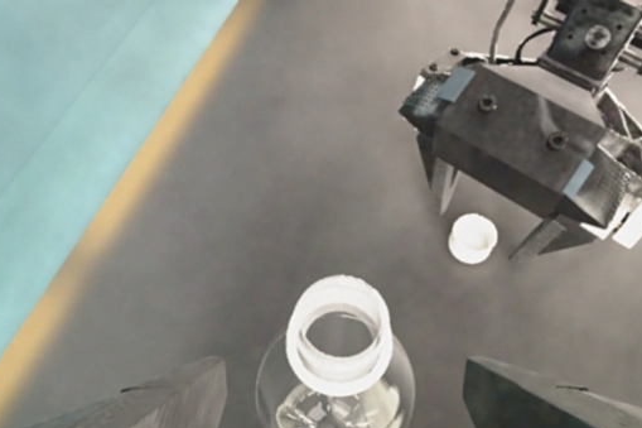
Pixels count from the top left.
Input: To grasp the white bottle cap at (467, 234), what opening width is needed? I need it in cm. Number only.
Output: 3.1
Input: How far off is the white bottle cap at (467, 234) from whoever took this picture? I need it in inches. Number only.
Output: 15.1
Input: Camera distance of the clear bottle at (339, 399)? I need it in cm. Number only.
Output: 16.0
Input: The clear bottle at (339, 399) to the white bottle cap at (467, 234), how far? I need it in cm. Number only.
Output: 25.0
